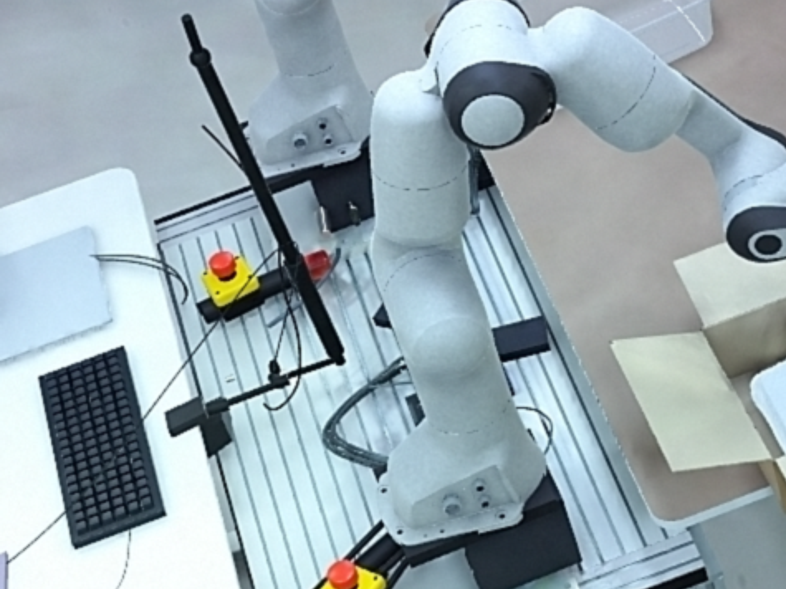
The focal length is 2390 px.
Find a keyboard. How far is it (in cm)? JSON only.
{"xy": [108, 392], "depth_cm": 345.3}
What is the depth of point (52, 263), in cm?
370.4
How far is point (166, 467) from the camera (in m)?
3.356
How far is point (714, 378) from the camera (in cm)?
297.5
